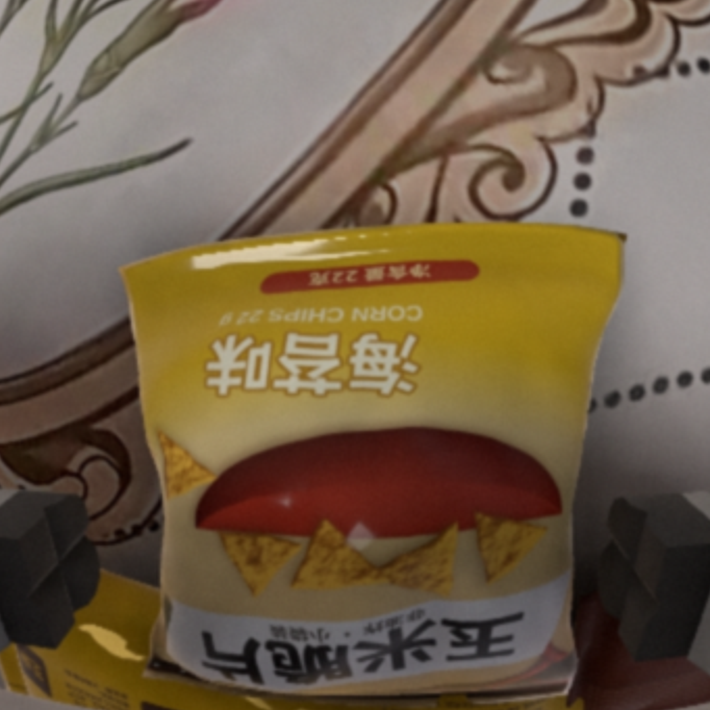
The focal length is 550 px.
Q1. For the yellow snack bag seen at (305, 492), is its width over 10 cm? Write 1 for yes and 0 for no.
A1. 0

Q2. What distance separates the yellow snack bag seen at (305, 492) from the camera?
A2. 6.8 cm.

